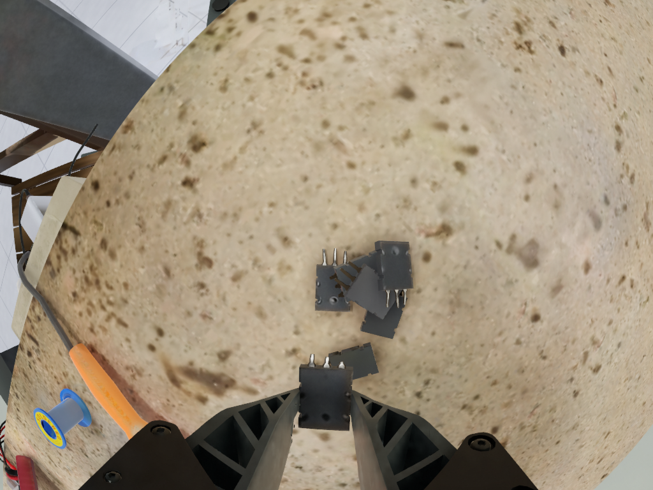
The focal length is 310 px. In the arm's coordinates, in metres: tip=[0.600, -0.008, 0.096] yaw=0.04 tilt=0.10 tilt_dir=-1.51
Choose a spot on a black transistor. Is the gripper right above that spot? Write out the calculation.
Black transistor: pixel (394, 279)
Going straight down, the gripper lands at: (329, 331)
Error right in the image ≈ 0.032 m
Error up in the image ≈ 0.035 m
Image right, in the arm's axes = (cos(yaw), sin(yaw)) = (cos(0.04), sin(0.04)) = (0.999, 0.040)
Image up, in the arm's axes = (-sin(yaw), cos(yaw)) = (-0.040, 0.999)
Move = error right · image right + error up · image up = 0.032 · (0.999, 0.040) + 0.035 · (-0.040, 0.999) = (0.031, 0.036) m
Goal = tip + move = (0.600, -0.008) + (0.031, 0.036) = (0.631, 0.028) m
Length of the move = √(0.031² + 0.036²) = 0.048 m
Lined up (within 0.02 m)? 0.048 ≥ 0.02, so no
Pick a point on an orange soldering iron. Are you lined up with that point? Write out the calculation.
Orange soldering iron: pixel (107, 392)
Going straight down, the gripper lands at: (329, 331)
Error right in the image ≈ -0.156 m
Error up in the image ≈ -0.058 m
Image right, in the arm's axes = (cos(yaw), sin(yaw)) = (cos(0.04), sin(0.04)) = (0.999, 0.040)
Image up, in the arm's axes = (-sin(yaw), cos(yaw)) = (-0.040, 0.999)
Move = error right · image right + error up · image up = -0.156 · (0.999, 0.040) + (-0.058) · (-0.040, 0.999) = (-0.154, -0.064) m
Goal = tip + move = (0.600, -0.008) + (-0.154, -0.064) = (0.446, -0.072) m
Length of the move = √((-0.154)² + (-0.064)²) = 0.167 m
Lined up (within 0.02 m)? 0.167 ≥ 0.02, so no
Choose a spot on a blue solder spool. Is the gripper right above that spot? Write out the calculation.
Blue solder spool: pixel (47, 425)
Going straight down, the gripper lands at: (329, 331)
Error right in the image ≈ -0.245 m
Error up in the image ≈ -0.112 m
Image right, in the arm's axes = (cos(yaw), sin(yaw)) = (cos(0.04), sin(0.04)) = (0.999, 0.040)
Image up, in the arm's axes = (-sin(yaw), cos(yaw)) = (-0.040, 0.999)
Move = error right · image right + error up · image up = -0.245 · (0.999, 0.040) + (-0.112) · (-0.040, 0.999) = (-0.240, -0.122) m
Goal = tip + move = (0.600, -0.008) + (-0.240, -0.122) = (0.360, -0.130) m
Length of the move = √((-0.240)² + (-0.122)²) = 0.269 m
Lined up (within 0.02 m)? 0.269 ≥ 0.02, so no
